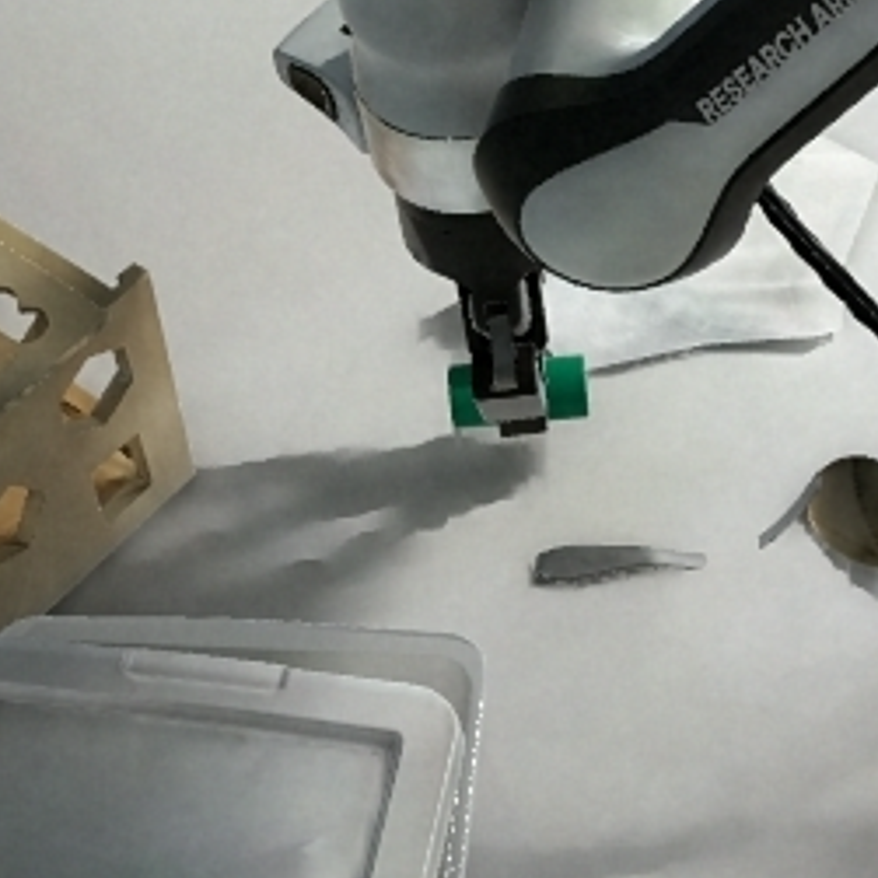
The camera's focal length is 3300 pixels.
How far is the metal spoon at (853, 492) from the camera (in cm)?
147.4
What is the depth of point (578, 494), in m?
1.482
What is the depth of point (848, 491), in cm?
146.8
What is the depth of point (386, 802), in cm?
124.6
